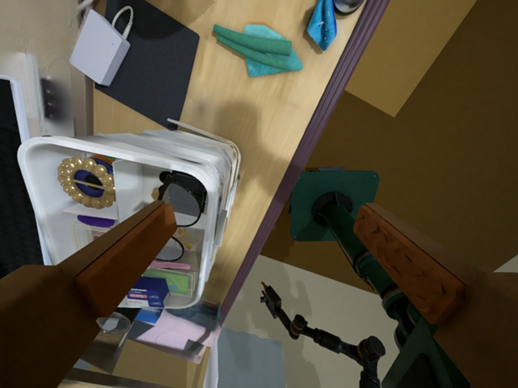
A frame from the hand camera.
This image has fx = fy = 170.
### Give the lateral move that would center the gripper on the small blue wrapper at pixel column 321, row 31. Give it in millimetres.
106 mm right or so.

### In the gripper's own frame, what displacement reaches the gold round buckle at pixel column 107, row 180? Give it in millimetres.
Move the gripper 178 mm left, 28 mm down and 121 mm forward.

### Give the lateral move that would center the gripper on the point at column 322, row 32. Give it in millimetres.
109 mm right or so.

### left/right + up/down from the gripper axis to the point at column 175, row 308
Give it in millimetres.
The sideways and vertical offset from the gripper's axis to the point at column 175, row 308 is 142 mm left and 249 mm down.

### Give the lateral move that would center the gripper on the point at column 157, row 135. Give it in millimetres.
176 mm left or so.

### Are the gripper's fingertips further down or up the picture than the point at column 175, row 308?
In the picture, the gripper's fingertips appear further up.

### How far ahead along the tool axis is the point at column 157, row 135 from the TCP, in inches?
Roughly 9.3 in.

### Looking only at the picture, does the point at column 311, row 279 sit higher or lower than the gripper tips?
The point at column 311, row 279 is lower in the picture.

